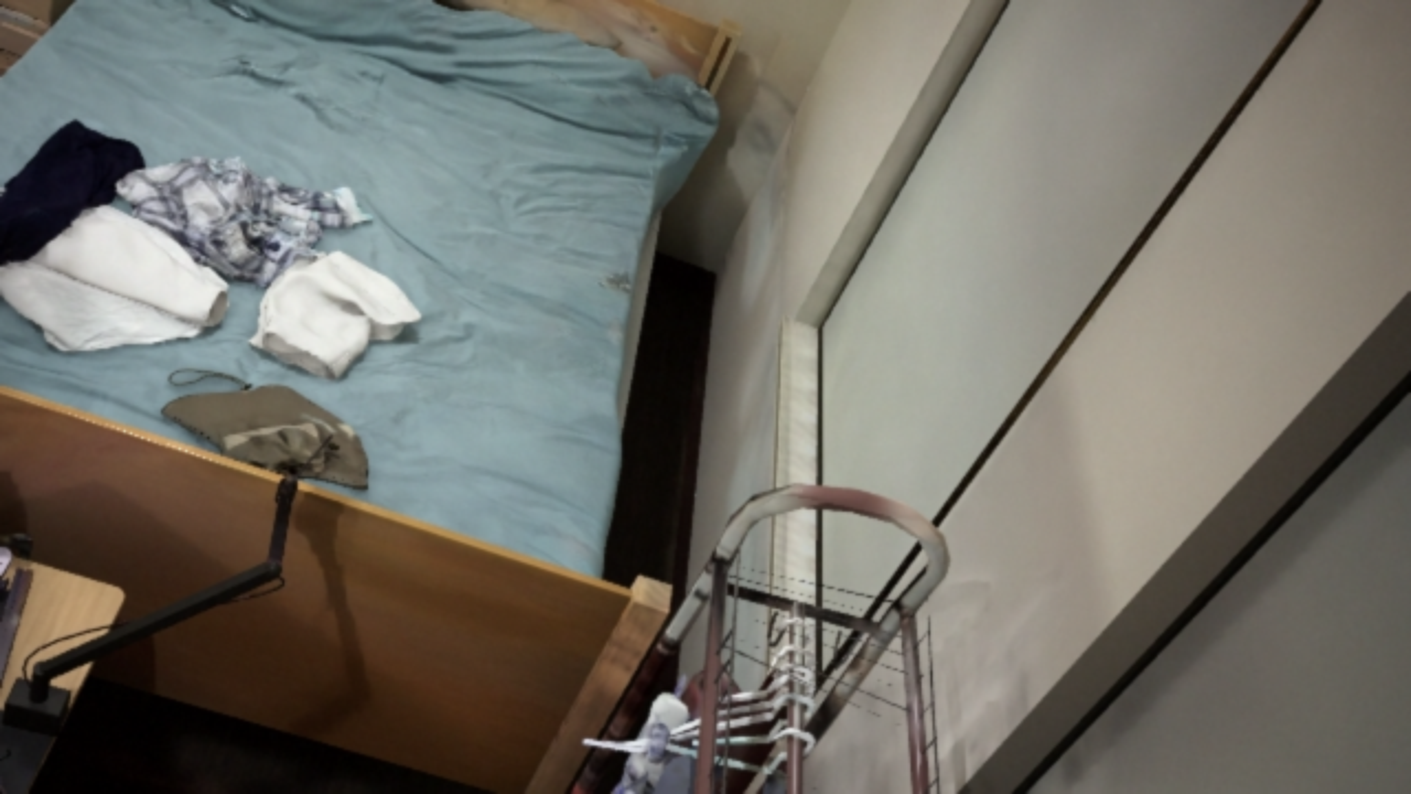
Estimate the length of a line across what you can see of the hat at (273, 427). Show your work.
Physical size ≈ 34.9 cm
Edges: (165, 405), (363, 447)
Apparent size = √((363 - 165)² + (447 - 405)²) = 202 px
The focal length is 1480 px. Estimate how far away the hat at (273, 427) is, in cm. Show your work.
Depth = focal length · physical size / apparent size = 1480 · 34.9 / 202 = 255.7 cm
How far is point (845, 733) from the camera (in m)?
2.39
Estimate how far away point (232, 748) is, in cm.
311.3
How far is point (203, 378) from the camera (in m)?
2.71
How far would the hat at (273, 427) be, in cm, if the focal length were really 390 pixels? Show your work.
Depth = focal length · physical size / apparent size = 390 · 34.9 / 202 = 67.4 cm
